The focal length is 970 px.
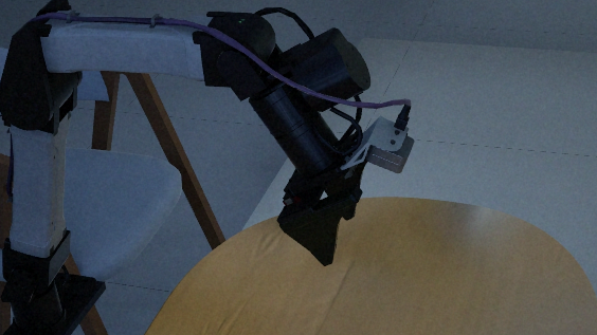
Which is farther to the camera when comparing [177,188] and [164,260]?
[164,260]

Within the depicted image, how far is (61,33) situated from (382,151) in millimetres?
364

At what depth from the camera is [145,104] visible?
2088 mm

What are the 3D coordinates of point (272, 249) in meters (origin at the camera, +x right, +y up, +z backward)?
(-0.039, -0.124, -1.460)

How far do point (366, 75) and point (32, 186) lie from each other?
0.434 metres

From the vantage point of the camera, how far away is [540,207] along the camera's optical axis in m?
2.500

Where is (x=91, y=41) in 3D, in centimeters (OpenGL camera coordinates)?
(-22.1, 13.4, -104.8)

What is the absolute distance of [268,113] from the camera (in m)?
1.046

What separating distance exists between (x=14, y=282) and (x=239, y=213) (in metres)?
1.360

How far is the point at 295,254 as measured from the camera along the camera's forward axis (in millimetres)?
1446

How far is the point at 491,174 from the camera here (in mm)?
2650

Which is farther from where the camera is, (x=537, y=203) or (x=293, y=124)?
(x=537, y=203)

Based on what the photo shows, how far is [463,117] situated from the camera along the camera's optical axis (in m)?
2.927

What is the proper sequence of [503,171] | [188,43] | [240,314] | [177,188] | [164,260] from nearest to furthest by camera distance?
1. [188,43]
2. [240,314]
3. [177,188]
4. [164,260]
5. [503,171]

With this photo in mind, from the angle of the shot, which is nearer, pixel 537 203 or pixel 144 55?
pixel 144 55

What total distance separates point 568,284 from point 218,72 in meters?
0.609

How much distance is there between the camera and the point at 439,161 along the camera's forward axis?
8.963ft

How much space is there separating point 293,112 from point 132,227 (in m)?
0.875

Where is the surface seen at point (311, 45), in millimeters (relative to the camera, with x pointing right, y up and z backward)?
(14, 127, -1015)

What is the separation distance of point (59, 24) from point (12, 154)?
0.207m

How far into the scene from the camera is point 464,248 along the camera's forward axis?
1.421m

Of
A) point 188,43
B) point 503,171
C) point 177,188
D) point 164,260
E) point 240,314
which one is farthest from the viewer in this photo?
point 503,171

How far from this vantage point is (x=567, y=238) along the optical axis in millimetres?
2381
